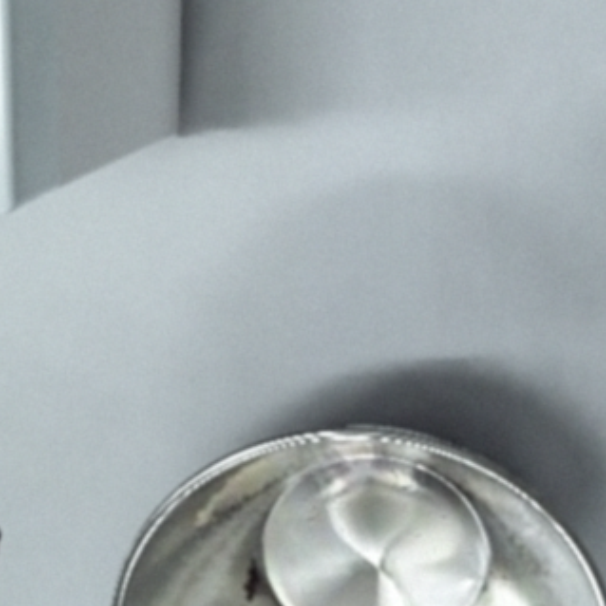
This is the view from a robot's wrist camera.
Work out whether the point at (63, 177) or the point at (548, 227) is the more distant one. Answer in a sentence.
In terms of distance to the camera, between the point at (63, 177) and the point at (548, 227) the larger belongs to the point at (548, 227).
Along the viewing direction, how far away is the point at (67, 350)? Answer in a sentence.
The image puts the point at (67, 350) at a depth of 35.6 cm.
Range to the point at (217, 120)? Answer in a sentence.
Seen from the camera, the point at (217, 120) lies at a depth of 31.8 cm.
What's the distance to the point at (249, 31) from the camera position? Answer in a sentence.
The image puts the point at (249, 31) at a depth of 30.6 cm.
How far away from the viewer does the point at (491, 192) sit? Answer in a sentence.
The z-distance from the camera to the point at (491, 192) is 31.1 cm.
